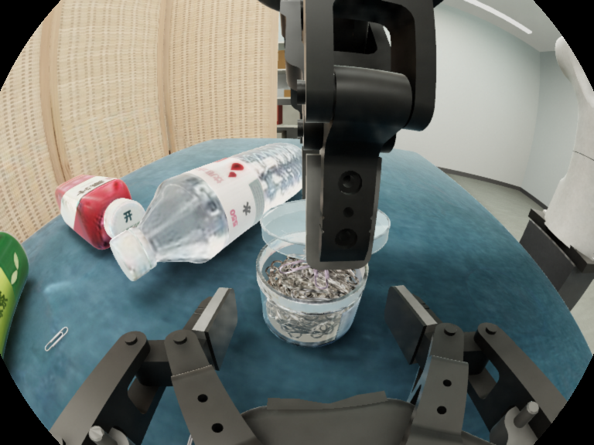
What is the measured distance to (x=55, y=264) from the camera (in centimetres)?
13.7

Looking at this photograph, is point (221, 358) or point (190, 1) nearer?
point (221, 358)

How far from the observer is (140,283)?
140 millimetres

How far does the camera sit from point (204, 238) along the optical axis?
0.449 feet

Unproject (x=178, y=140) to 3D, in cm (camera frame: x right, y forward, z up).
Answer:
(-52.4, 84.7, 36.0)

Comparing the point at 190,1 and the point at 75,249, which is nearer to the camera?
the point at 75,249

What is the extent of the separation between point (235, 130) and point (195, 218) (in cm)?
83.0

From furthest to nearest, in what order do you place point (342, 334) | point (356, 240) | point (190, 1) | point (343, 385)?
point (190, 1), point (342, 334), point (343, 385), point (356, 240)

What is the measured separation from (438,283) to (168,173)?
448 mm

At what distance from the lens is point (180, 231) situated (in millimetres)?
128

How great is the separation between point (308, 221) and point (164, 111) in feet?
3.37

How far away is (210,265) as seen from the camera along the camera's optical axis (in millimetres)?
164

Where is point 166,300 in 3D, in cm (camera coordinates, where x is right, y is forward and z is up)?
(-8.9, 12.9, -5.4)

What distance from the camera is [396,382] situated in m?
0.09

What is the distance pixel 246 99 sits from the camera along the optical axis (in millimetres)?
783

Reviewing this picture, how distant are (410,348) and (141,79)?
103.8cm

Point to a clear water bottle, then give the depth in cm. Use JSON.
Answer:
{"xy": [241, 189], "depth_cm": 16.4}

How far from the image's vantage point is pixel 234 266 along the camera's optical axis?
16.4cm
